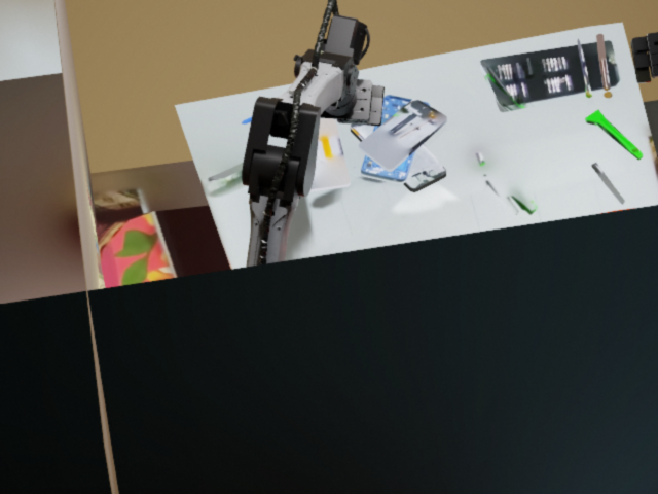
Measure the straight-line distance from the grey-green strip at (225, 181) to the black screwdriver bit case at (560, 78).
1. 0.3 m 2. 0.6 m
2.
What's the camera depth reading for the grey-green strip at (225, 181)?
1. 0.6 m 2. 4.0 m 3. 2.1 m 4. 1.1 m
2.
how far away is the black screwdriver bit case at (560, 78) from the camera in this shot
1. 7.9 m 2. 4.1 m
2.
